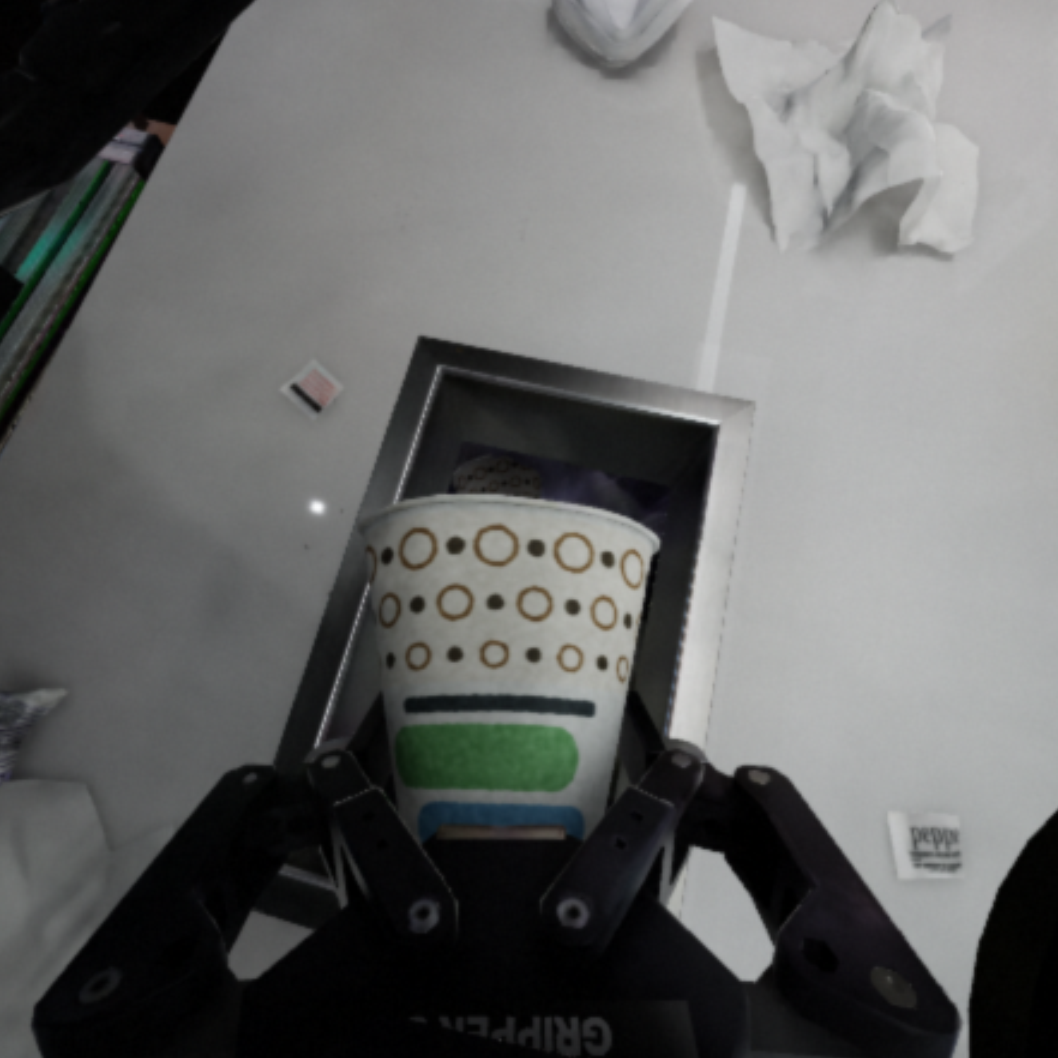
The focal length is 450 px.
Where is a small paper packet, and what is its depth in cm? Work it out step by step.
Location: (917, 850)
Edges: (892, 844), (962, 844)
Apparent size = 962 − 892 = 70 px
True size ≈ 2.8 cm
Depth = focal length × true size ÷ apparent size = 450 × 2.8 ÷ 70 = 18.0 cm
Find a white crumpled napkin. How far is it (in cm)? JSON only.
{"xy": [867, 128], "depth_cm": 24.5}
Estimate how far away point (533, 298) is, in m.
0.258
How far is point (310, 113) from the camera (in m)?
0.296
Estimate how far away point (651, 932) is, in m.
0.082
